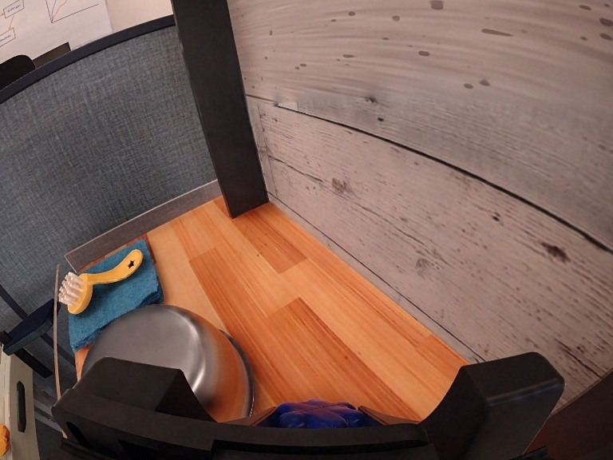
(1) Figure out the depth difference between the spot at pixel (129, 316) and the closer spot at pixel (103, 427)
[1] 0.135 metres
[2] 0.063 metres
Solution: 1
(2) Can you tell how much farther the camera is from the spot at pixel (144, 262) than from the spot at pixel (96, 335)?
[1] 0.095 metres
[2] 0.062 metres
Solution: 2
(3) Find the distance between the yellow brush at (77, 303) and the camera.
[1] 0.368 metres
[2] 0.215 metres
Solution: 2
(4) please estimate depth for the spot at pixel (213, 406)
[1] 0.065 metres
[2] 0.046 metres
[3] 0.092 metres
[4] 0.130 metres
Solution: 4
